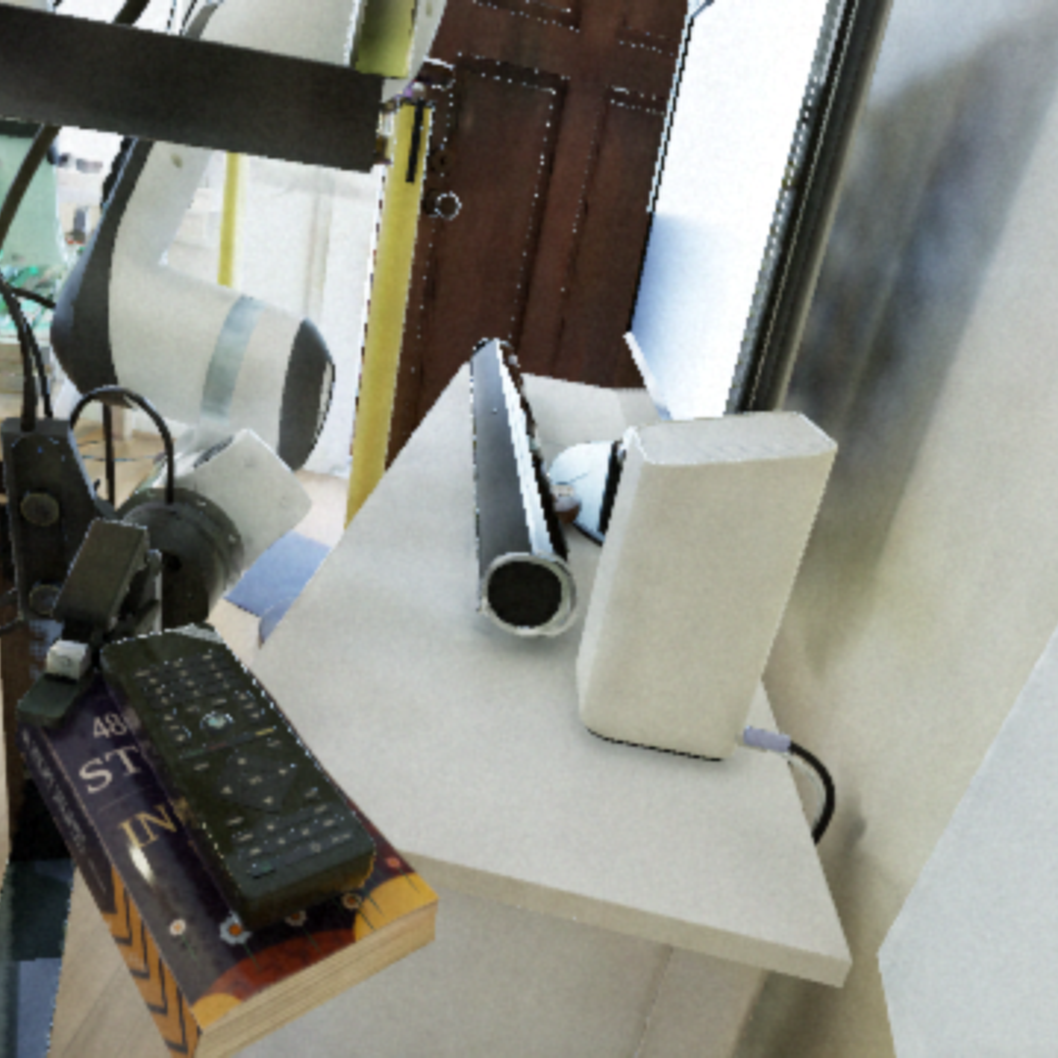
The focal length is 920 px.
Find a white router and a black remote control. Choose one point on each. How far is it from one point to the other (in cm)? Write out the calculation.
White router: pixel (715, 533), depth ≈ 53.0 cm
Black remote control: pixel (251, 830), depth ≈ 34.0 cm
Offset across the image ≈ 25.8 cm
Depth offset = 53.0 - 34.0 = 19.0 cm
Straight-line distance = sqrt(offset across the image^2 + depth offset^2) = sqrt(25.8^2 + 19.0^2) = 32.0 cm
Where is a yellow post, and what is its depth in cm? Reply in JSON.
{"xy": [365, 471], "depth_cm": 169.7}
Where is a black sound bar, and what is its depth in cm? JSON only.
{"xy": [509, 506], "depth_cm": 75.9}
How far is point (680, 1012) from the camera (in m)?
0.506
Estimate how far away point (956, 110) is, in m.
0.681
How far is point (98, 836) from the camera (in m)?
0.366
